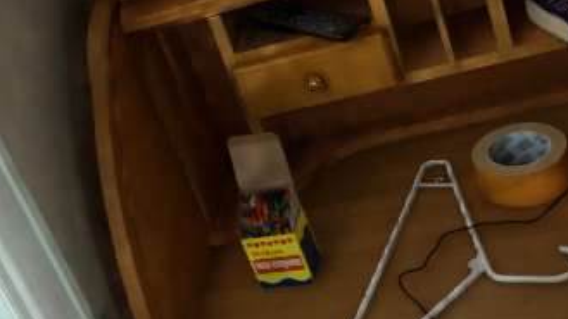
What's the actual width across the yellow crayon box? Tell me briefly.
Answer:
0.08 metres wide.
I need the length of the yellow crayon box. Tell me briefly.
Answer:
around 0.20 metres
